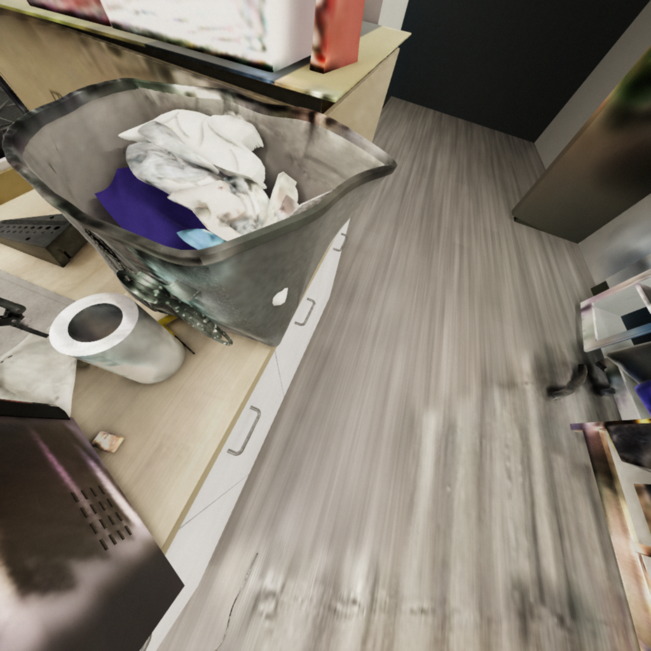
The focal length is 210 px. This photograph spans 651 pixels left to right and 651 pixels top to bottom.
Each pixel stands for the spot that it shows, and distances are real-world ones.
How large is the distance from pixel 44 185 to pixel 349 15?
477mm

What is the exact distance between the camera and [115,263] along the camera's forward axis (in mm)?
283

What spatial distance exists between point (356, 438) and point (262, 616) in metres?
0.763

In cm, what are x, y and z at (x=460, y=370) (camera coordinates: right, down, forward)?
(96.4, 32.0, 151.2)

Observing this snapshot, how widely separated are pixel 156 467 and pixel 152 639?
525 millimetres

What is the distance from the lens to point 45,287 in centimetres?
47.0

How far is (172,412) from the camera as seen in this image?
1.281ft

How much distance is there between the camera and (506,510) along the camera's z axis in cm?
114.0

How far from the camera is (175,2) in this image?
28.6 cm

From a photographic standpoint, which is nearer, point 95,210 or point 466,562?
point 95,210

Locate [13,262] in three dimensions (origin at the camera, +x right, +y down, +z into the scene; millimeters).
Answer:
(-717, -144, 486)

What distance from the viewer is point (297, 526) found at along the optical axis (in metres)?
0.990

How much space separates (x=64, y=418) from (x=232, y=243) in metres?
0.408

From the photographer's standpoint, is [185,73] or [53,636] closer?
[53,636]

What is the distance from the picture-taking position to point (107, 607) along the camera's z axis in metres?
0.203

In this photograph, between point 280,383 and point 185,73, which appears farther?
point 280,383

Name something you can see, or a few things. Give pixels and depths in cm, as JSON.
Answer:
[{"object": "grey cylinder", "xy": [108, 327], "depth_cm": 34.6}, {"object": "red box", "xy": [327, 37], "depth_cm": 30.2}, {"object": "off-white crumpled cloth", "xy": [226, 205], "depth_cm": 31.7}, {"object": "white crumpled cloth", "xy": [180, 151], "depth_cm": 29.2}]

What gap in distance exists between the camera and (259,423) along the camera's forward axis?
2.423 feet
